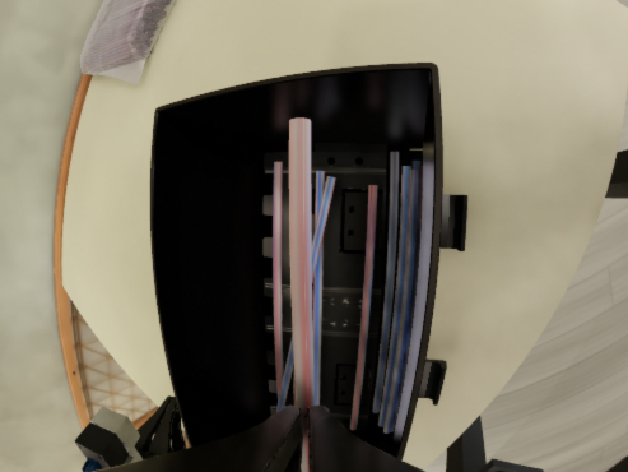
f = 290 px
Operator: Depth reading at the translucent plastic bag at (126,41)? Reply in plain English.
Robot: The translucent plastic bag at (126,41) has a depth from the camera of 287 mm.
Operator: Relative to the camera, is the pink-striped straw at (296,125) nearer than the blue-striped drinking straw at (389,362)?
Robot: Yes.
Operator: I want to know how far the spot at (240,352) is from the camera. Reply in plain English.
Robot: From where the picture was taken, the spot at (240,352) is about 180 mm away.
